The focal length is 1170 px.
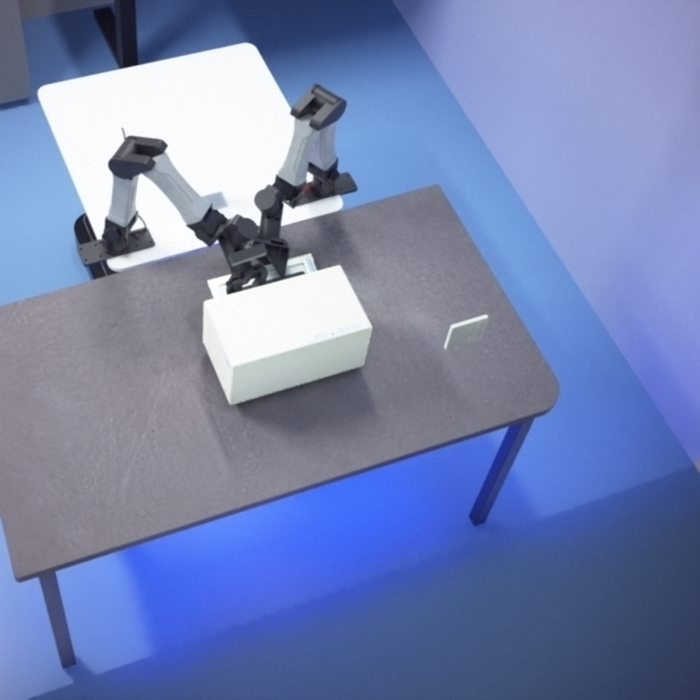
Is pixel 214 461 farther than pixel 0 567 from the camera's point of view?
No

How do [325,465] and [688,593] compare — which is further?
[688,593]

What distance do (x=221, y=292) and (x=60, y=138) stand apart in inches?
29.12

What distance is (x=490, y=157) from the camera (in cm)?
453.4

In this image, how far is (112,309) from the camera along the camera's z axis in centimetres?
300.8

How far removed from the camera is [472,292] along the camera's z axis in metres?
3.175

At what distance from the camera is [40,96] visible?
3.399m

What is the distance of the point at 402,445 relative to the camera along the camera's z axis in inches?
113.40

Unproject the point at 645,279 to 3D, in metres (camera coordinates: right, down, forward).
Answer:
(0.967, -0.229, 3.815)

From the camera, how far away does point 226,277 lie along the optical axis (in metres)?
3.024

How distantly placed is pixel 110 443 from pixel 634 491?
70.84 inches

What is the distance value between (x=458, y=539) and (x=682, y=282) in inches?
41.74

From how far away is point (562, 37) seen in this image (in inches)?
152.27

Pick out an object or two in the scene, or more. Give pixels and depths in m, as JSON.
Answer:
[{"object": "toaster oven", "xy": [266, 341], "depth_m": 2.761}]

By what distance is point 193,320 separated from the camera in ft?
9.897

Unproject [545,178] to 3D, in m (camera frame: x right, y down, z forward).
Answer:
(0.708, -0.622, 4.220)

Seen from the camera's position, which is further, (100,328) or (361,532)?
(361,532)

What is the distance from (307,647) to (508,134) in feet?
6.846
